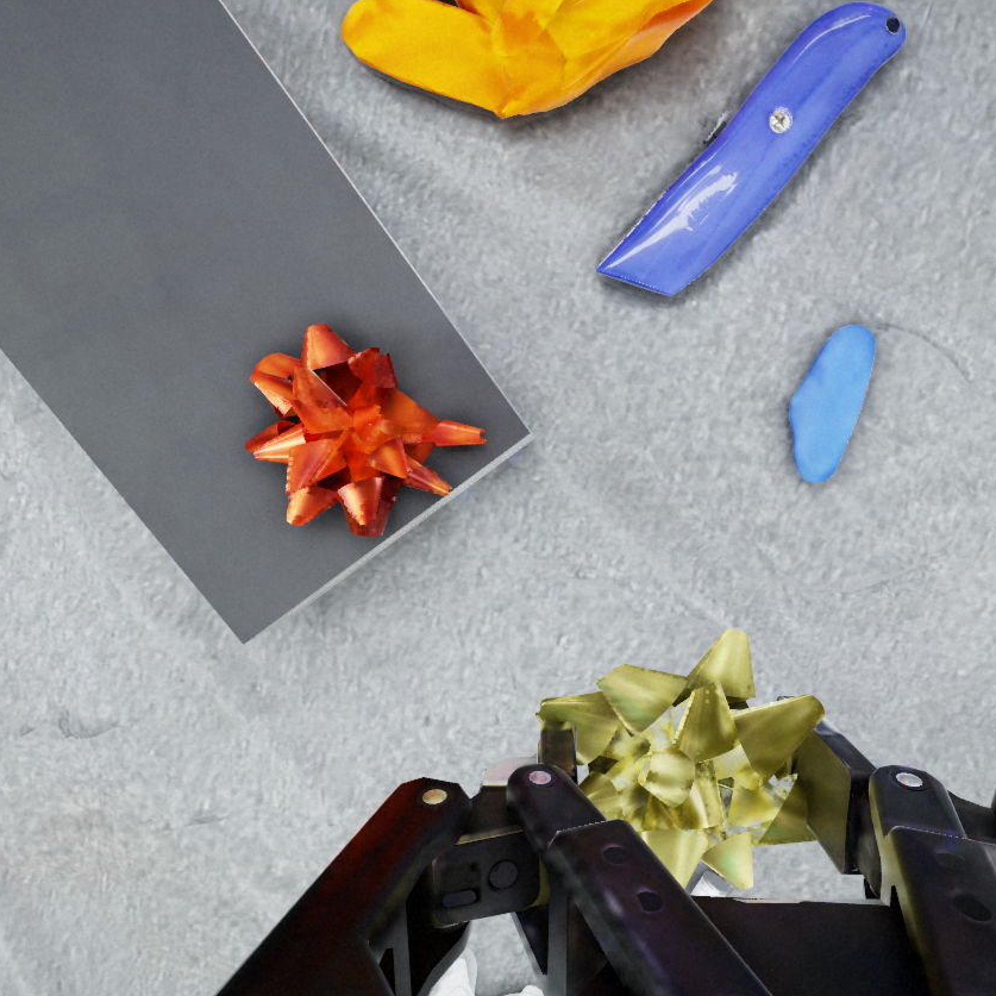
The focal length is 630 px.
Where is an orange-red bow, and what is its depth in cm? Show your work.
Location: (349, 409)
Endpoints: (254, 368), (399, 487)
Span in the image = sqrt((399 - 254)^2 + (487 - 368)^2) = 188 px
Physical span: about 5.8 cm
Distance = focal length * physical span / span in the image = 630 * 5.8 / 188 = 19.4 cm
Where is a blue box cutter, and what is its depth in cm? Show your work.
Location: (745, 187)
Endpoints: (717, 119), (790, 179)
Span in the image = sqrt((790 - 717)^2 + (179 - 119)^2) = 94 px
Physical span: about 3.6 cm
Distance = focal length * physical span / span in the image = 630 * 3.6 / 94 = 24.1 cm
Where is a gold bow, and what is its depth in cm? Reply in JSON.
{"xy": [705, 745], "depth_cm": 13.2}
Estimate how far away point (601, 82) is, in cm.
25.4
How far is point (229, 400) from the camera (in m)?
0.217
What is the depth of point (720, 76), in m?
0.249
